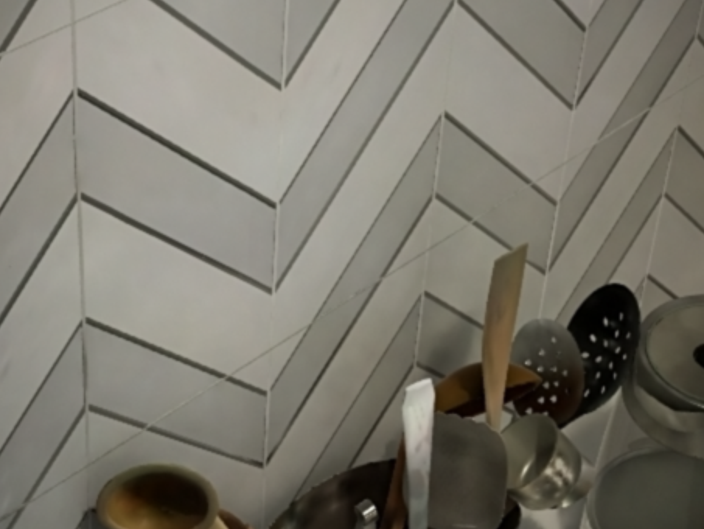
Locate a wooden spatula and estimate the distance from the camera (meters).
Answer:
[512,280], 1.252 meters

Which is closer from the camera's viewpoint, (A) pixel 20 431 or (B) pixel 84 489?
(A) pixel 20 431

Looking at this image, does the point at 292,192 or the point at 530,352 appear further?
the point at 530,352

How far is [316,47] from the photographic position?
3.581 feet

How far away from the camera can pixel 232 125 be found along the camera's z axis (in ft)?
3.50

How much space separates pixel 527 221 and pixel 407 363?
5.39 inches

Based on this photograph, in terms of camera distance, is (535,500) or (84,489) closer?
(84,489)

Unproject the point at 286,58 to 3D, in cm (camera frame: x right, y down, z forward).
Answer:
(-3.7, -11.5, 107.7)

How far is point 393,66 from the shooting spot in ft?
3.81

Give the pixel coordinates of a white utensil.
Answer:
(418, 455)

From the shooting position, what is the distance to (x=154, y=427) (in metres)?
1.15

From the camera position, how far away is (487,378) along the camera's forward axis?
4.110 feet

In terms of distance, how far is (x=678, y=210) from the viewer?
1.58 metres

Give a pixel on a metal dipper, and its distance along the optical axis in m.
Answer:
(540, 439), 1.339 m

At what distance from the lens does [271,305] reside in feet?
3.89

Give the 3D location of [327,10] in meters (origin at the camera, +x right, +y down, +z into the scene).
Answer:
(-0.014, -0.143, 1.084)

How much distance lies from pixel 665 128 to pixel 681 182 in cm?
8.6

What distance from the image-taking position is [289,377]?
1244 millimetres

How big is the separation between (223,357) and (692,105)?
0.51m

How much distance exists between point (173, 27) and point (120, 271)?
0.15 meters
